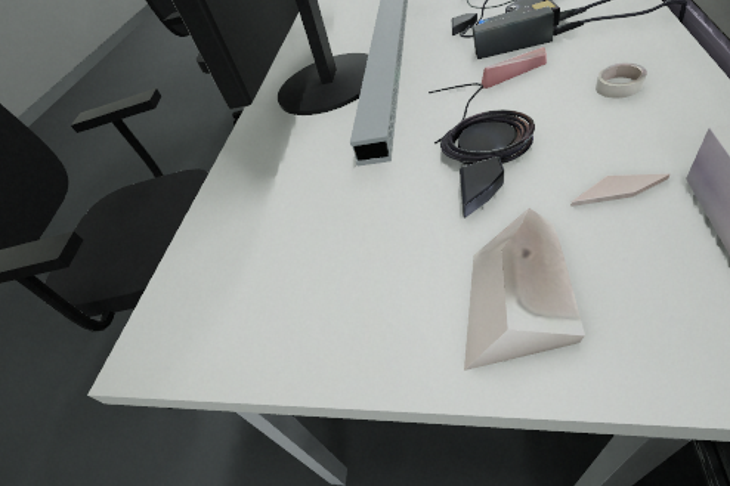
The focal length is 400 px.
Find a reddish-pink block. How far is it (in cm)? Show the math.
Location: (494, 71)
Endpoints: (481, 79), (546, 56)
Apparent size = √((546 - 481)² + (79 - 56)²) = 69 px
Actual size ≈ 9.8 cm
Distance from the camera = focal length × actual size / apparent size = 400 × 9.8 / 69 = 56.8 cm
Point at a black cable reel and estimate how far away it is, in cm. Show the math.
Location: (486, 126)
Endpoints: (442, 139), (533, 135)
Apparent size = √((533 - 442)² + (139 - 135)²) = 91 px
Actual size ≈ 10.4 cm
Distance from the camera = focal length × actual size / apparent size = 400 × 10.4 / 91 = 45.7 cm
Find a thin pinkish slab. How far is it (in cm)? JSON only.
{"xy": [625, 189], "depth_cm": 39.4}
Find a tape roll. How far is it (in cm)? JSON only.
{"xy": [618, 92], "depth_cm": 48.6}
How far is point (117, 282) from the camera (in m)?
0.97
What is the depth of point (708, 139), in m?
0.35
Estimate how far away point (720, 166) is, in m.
0.34
